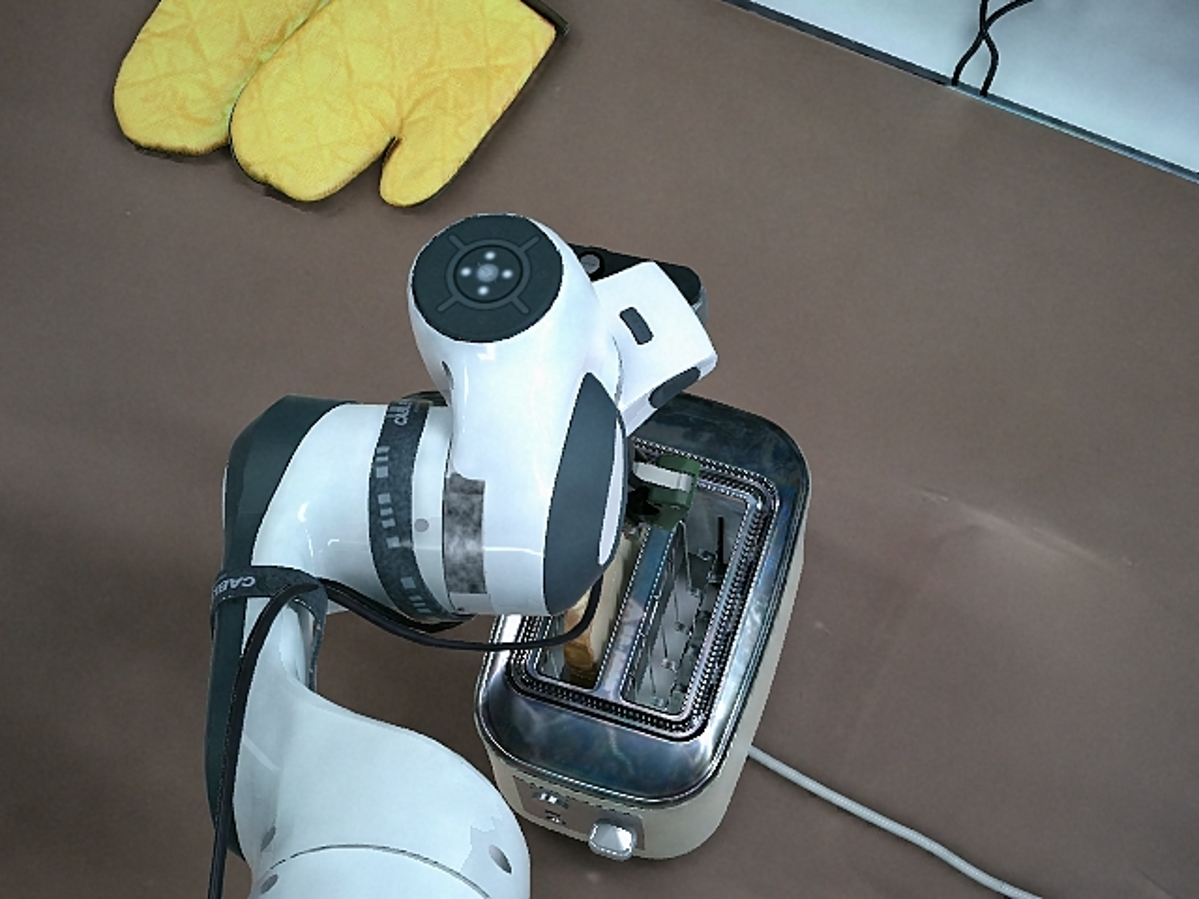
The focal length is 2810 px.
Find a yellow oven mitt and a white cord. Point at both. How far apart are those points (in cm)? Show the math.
Yellow oven mitt: pixel (330, 98), depth ~ 194.0 cm
White cord: pixel (814, 787), depth ~ 179.4 cm
Difference across the image ~ 56.1 cm
Depth difference = 194.0 - 179.4 = 14.6 cm
Total distance = sqrt(difference across the image**2 + depth difference**2) = sqrt(56.1**2 + 14.6**2) = 58.0 cm
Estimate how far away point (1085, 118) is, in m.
1.961
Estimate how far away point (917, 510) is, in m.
1.860
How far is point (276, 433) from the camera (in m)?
1.282
